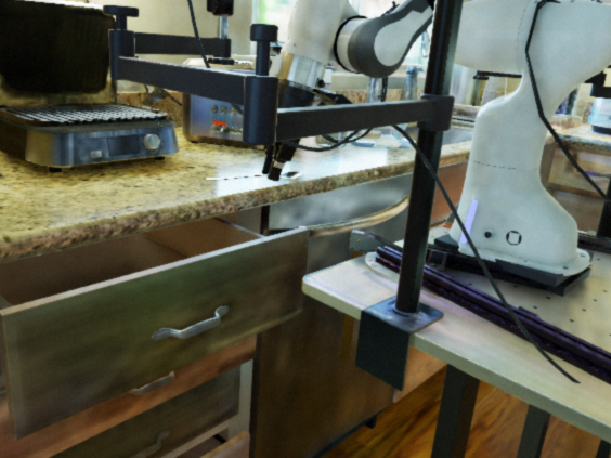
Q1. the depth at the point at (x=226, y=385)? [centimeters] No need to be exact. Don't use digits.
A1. one hundred eight centimetres

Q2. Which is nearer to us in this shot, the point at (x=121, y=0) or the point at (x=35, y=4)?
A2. the point at (x=35, y=4)

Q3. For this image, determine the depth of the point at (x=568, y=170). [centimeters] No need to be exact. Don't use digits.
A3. two hundred thirteen centimetres

